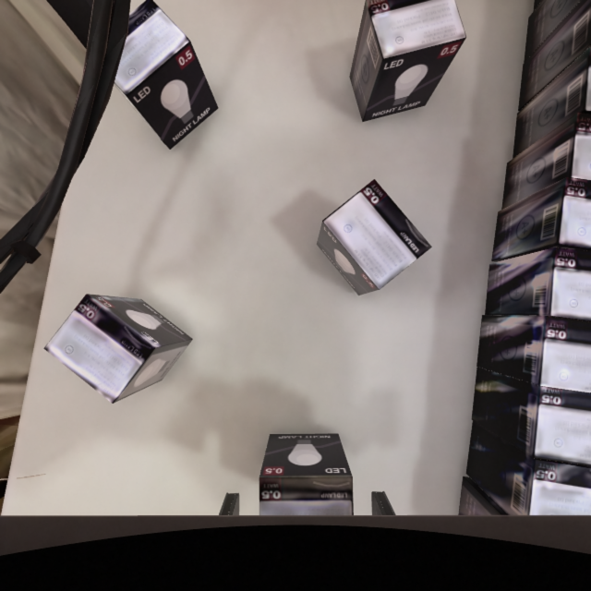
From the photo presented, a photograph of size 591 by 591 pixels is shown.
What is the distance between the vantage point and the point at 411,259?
0.17 m

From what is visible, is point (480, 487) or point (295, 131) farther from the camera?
point (295, 131)

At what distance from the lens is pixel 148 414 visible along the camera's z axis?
0.22 metres

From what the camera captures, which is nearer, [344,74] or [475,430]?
[475,430]

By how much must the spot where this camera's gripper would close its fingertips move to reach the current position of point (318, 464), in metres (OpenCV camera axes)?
(0.008, -0.018, 0.006)

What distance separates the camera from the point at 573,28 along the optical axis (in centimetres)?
18.7

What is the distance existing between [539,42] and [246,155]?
226mm

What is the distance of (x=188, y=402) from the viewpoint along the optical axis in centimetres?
22.3

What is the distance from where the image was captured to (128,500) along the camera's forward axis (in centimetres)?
21.9

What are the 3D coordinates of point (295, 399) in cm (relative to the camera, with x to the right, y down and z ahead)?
(0.0, 7.6, 22.2)

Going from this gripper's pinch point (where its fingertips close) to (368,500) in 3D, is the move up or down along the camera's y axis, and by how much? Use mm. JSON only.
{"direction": "down", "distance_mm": 32}

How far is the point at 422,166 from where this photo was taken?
230mm

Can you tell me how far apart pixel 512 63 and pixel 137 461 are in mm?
412

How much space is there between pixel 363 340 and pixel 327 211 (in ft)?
0.33

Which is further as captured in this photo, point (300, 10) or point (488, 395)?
point (300, 10)

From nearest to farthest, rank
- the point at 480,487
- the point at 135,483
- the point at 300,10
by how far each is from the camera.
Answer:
1. the point at 480,487
2. the point at 135,483
3. the point at 300,10

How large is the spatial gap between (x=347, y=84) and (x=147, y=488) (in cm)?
33.8

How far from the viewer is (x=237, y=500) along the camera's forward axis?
0.16 meters

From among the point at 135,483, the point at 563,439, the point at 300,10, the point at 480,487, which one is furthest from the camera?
the point at 300,10

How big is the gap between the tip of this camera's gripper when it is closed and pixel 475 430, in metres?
0.13

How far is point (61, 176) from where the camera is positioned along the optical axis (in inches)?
4.48

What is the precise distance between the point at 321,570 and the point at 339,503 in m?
0.17

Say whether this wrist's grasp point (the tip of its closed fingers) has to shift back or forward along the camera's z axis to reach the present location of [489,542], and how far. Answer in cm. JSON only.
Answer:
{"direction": "back", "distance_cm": 15.0}

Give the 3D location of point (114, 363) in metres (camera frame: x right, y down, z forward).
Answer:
(-0.099, 0.037, 0.166)

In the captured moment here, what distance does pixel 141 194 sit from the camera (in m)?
0.23

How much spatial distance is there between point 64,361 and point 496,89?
0.35m

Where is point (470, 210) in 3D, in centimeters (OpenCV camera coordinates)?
(13.1, -6.4, 22.8)
